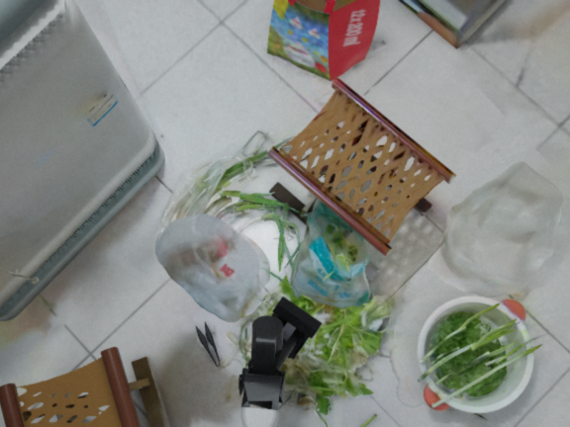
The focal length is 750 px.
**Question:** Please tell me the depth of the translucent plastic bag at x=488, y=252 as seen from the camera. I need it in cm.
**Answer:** ~174 centimetres.

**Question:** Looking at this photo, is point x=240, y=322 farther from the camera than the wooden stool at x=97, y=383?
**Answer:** Yes.

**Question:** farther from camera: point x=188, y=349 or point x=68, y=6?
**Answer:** Point x=188, y=349.

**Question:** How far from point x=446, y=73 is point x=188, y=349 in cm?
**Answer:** ~95 centimetres.

